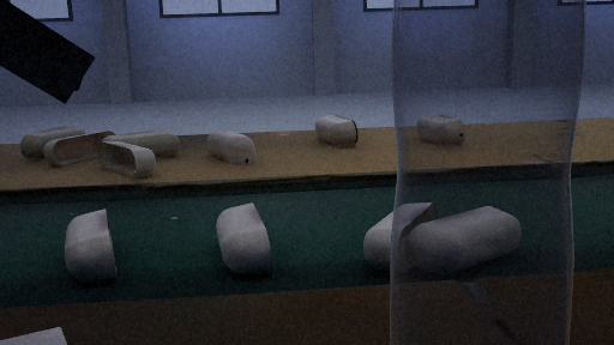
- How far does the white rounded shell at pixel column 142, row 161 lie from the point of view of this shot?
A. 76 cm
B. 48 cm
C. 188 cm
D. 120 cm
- A. 76 cm
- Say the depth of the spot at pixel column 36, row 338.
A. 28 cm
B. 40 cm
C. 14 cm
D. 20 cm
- A. 28 cm
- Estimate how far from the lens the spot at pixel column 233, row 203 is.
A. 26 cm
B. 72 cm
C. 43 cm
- B. 72 cm
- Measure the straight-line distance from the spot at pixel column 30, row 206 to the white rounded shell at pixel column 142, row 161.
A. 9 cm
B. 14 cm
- B. 14 cm
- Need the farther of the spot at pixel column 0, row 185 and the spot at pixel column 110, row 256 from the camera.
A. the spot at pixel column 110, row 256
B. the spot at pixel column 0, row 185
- B. the spot at pixel column 0, row 185
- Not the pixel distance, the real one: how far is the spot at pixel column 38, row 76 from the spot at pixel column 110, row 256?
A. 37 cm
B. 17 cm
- A. 37 cm
